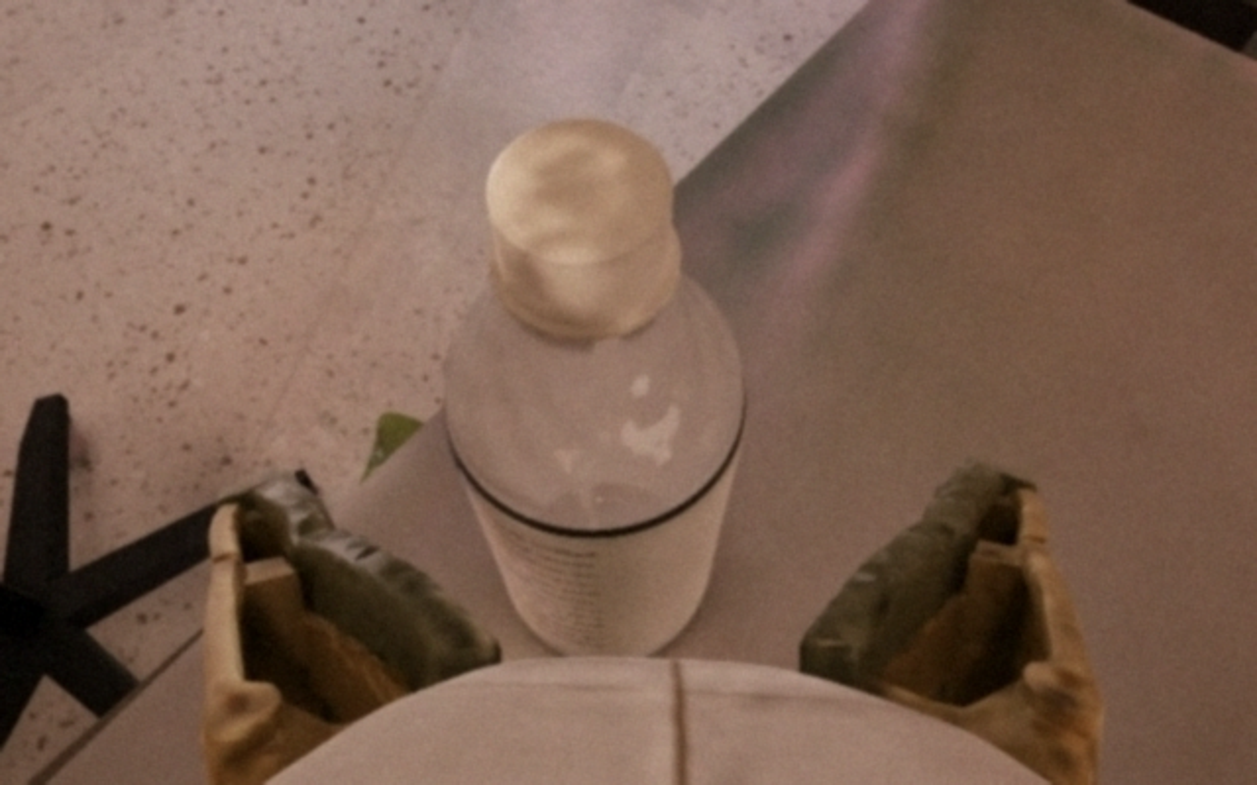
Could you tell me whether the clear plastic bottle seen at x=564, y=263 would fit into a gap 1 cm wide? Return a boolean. false
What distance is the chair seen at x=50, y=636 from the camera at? 99.5 cm
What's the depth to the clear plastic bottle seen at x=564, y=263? 13.1 cm
